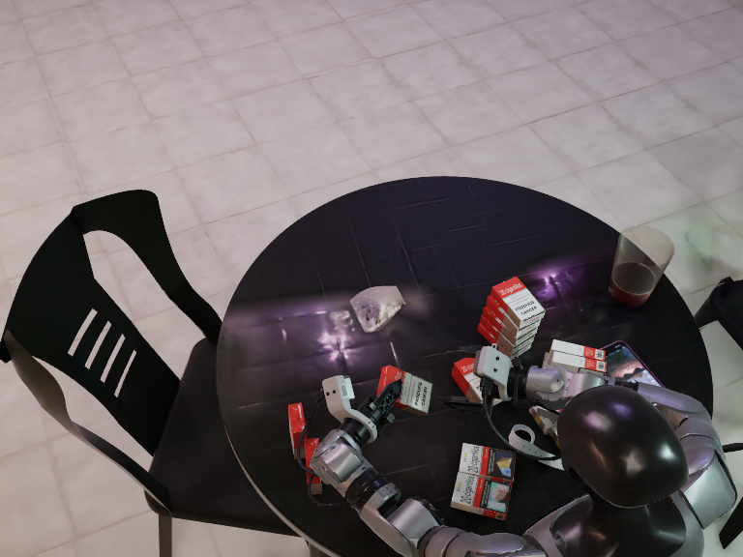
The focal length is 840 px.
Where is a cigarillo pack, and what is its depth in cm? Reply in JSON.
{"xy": [415, 397], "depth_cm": 138.9}
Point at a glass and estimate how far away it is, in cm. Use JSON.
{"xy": [637, 264], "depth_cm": 155.5}
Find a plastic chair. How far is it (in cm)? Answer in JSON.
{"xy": [46, 299], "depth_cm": 154.2}
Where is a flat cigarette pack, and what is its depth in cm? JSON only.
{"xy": [484, 497], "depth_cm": 137.7}
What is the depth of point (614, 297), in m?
1.667
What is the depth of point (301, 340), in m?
1.604
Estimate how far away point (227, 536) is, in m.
2.151
